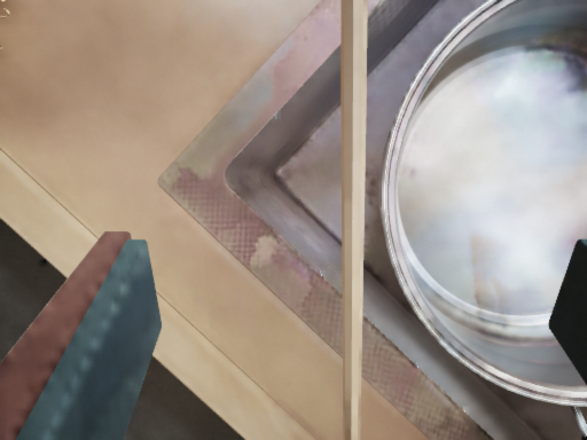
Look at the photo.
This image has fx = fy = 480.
What's farther from the viewpoint: the surface at (x=556, y=335) or the surface at (x=345, y=416)?
The surface at (x=345, y=416) lies farther out.
What's farther from the viewpoint: the surface at (x=569, y=393) or the surface at (x=352, y=367)?
The surface at (x=569, y=393) lies farther out.
What's farther from the viewpoint: the surface at (x=571, y=76) or the surface at (x=100, y=417)?
The surface at (x=571, y=76) lies farther out.
